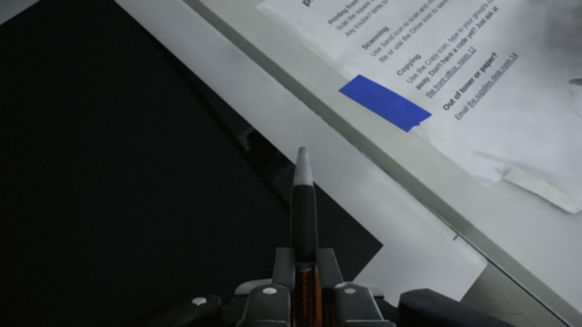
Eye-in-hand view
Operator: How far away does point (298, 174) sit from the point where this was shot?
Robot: 165 millimeters
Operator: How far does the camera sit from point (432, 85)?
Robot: 295 millimeters
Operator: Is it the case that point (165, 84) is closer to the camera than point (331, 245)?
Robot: No
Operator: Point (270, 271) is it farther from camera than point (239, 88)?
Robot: No
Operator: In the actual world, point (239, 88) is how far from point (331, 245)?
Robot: 126 millimeters
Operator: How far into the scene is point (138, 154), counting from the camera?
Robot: 253 millimeters
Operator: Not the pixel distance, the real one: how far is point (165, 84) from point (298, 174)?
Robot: 154 millimeters
